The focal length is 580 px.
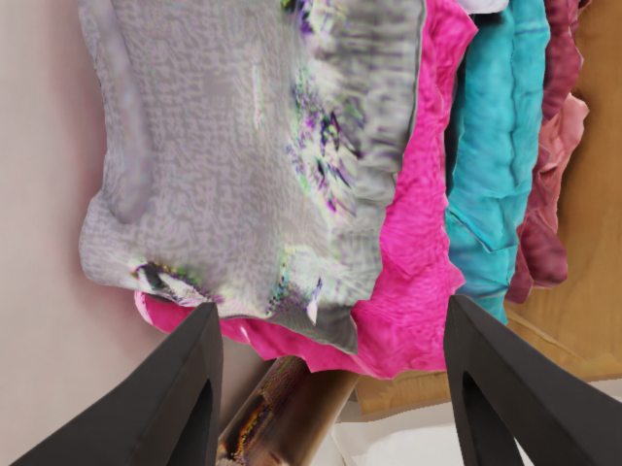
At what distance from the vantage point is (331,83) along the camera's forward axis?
0.163 meters

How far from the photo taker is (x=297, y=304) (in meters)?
0.209

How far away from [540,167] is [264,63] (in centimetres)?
13.8

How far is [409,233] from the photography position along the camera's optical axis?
0.192 m

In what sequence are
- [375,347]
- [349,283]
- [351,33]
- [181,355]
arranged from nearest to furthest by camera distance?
[181,355]
[351,33]
[349,283]
[375,347]

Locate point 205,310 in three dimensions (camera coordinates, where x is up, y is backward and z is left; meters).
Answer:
(-0.014, -0.107, 0.019)

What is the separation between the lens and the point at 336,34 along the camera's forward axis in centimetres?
15.5

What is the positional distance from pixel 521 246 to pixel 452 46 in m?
0.151

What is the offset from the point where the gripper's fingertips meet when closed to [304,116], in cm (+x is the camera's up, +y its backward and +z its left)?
(5.3, -6.0, 0.6)

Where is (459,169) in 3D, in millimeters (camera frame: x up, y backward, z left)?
(25, -231, -59)

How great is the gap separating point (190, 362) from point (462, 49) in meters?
0.131

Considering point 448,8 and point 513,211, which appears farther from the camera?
point 513,211

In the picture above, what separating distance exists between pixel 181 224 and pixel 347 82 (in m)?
0.109

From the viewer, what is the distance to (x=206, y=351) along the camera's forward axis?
0.331ft

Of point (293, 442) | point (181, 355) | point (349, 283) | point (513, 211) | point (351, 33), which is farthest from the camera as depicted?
point (293, 442)

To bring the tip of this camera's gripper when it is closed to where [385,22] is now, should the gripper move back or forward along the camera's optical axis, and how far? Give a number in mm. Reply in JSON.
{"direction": "forward", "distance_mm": 32}

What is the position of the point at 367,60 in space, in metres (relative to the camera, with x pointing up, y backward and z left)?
(0.046, -0.156, -0.015)

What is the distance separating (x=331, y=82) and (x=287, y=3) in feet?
0.091

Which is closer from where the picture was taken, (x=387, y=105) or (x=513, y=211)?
(x=387, y=105)

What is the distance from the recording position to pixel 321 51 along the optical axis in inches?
6.28

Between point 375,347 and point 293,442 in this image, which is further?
point 293,442

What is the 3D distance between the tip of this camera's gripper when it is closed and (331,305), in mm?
82

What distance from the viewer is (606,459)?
6.0cm

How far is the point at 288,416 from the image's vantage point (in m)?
0.360

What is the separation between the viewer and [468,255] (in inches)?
9.43

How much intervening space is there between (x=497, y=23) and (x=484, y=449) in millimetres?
150

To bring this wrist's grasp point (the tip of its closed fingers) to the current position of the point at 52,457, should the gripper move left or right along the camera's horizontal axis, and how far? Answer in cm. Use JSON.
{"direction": "left", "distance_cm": 3.3}
